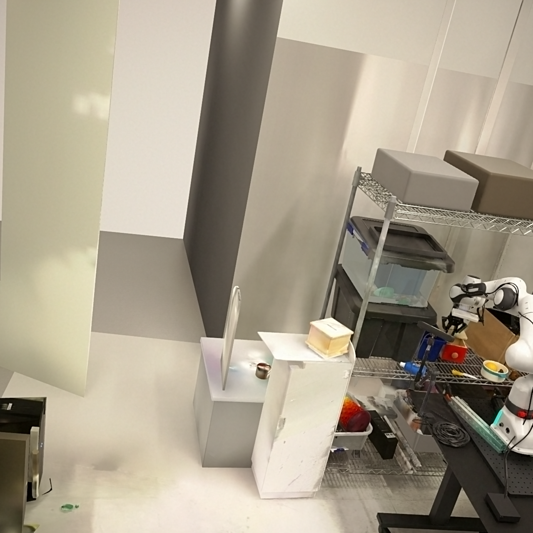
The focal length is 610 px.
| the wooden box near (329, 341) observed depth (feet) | 9 |
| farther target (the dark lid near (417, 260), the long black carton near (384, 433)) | long black carton |
